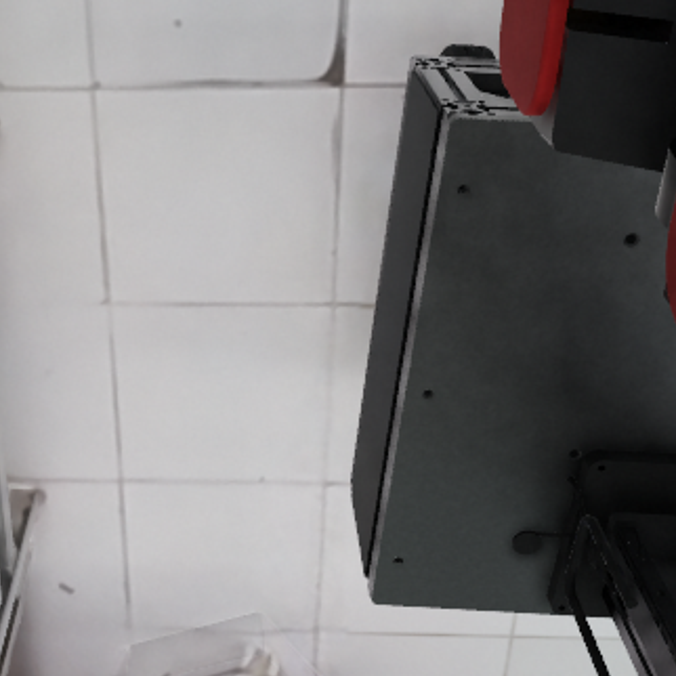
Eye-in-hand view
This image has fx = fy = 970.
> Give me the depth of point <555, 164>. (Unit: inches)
31.3
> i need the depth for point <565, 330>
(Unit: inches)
34.5
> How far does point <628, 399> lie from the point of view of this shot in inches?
36.3
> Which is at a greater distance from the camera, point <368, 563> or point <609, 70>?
point <368, 563>
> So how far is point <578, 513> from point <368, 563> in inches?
8.5
